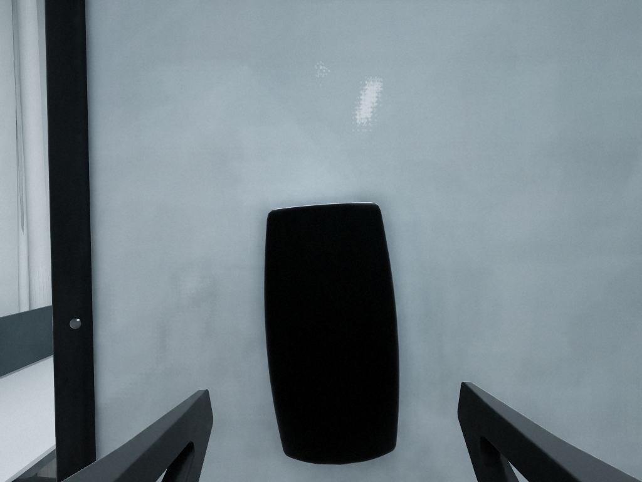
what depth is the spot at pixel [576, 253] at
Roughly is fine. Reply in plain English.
The photo places the spot at pixel [576, 253] at a depth of 16 cm.
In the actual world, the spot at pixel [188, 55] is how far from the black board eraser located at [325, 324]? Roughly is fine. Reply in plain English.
From the spot at pixel [188, 55] to the black board eraser located at [325, 324] it is 15 cm.
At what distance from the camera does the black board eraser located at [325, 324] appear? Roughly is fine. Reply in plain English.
The estimated depth of the black board eraser located at [325, 324] from the camera is 12 cm.
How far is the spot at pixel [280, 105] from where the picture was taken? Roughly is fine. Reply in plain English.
Relative to the camera, the spot at pixel [280, 105] sits at a depth of 16 cm.
